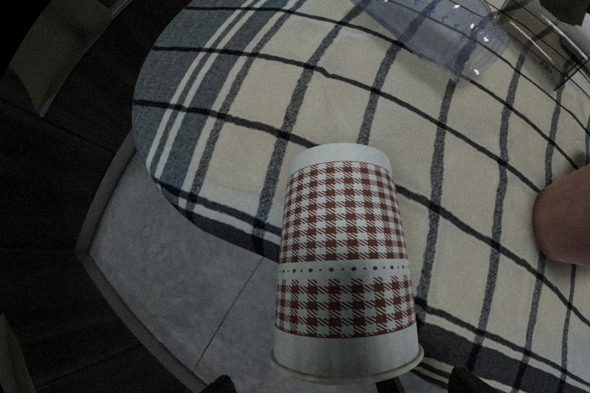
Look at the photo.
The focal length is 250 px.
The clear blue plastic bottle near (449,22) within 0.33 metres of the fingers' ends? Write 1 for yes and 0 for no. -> 1
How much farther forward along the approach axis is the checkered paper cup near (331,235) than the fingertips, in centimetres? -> 2.5 centimetres
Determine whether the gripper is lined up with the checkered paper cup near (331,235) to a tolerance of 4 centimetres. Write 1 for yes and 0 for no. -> 0
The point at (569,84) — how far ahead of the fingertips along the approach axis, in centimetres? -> 13.6 centimetres
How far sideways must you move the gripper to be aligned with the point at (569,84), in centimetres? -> Right by 25.5 centimetres
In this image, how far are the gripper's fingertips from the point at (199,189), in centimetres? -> 14.7 centimetres
